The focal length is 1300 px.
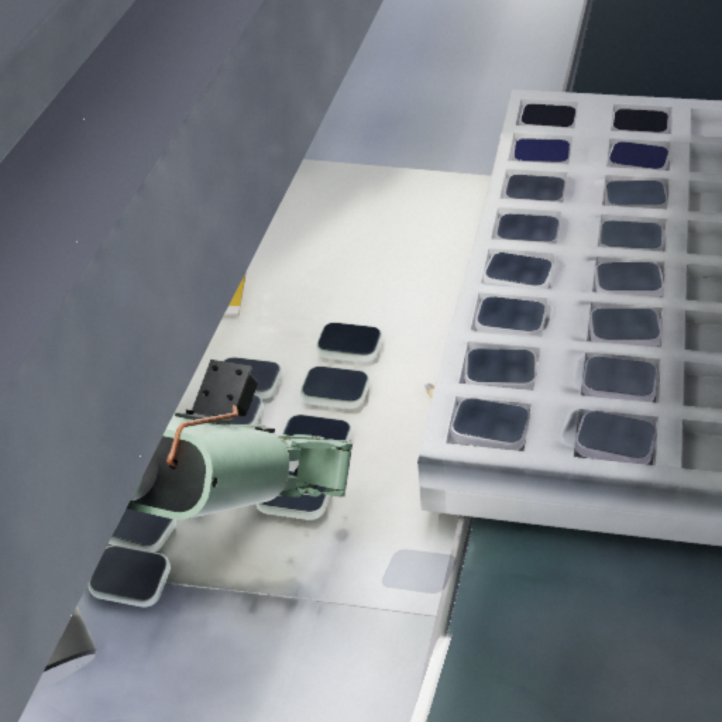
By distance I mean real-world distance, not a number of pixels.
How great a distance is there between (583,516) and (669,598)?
72 mm

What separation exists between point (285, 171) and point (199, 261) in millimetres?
114

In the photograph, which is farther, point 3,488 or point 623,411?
point 623,411

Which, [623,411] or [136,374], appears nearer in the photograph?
[136,374]

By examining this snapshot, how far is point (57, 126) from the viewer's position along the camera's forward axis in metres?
0.460

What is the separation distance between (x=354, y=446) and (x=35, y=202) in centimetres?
53.2

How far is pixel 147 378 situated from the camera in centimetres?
45.3

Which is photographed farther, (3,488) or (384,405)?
(384,405)

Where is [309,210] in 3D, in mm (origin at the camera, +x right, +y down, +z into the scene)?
(-46, -135, 1167)

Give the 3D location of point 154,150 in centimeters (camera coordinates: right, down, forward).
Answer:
(-7.1, -7.2, 44.4)

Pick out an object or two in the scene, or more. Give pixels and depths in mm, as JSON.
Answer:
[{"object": "dark-topped rounded block", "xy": [628, 443], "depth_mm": 804}]

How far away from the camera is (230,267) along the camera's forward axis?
52.9 centimetres

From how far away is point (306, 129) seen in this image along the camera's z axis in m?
0.618

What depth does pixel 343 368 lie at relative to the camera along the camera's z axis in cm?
98.0

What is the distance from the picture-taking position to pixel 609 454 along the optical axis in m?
0.800

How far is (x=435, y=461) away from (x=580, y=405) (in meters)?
0.105

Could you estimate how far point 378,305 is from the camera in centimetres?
105.7

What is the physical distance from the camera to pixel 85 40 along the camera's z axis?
493 millimetres
